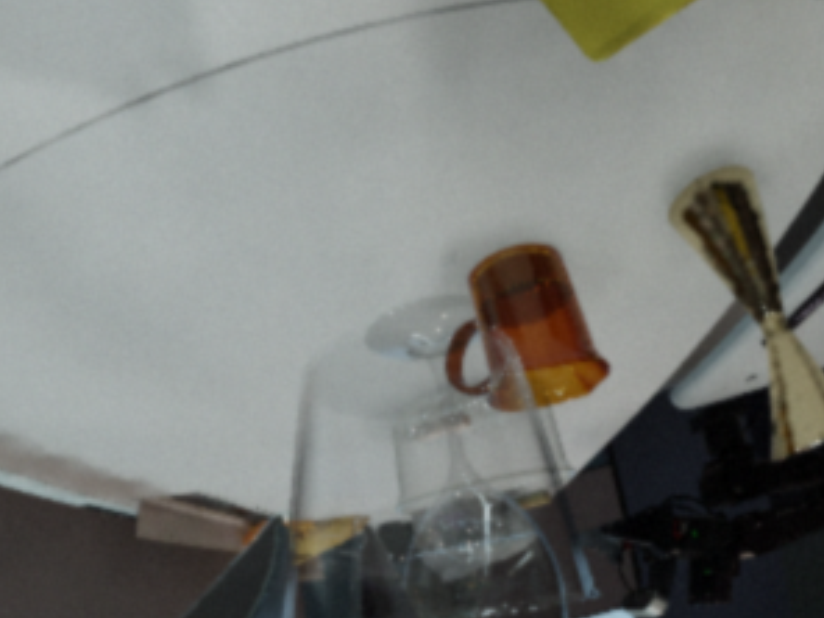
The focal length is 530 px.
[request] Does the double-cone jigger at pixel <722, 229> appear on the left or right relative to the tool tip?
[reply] right
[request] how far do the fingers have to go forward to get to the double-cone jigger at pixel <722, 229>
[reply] about 12.1 centimetres
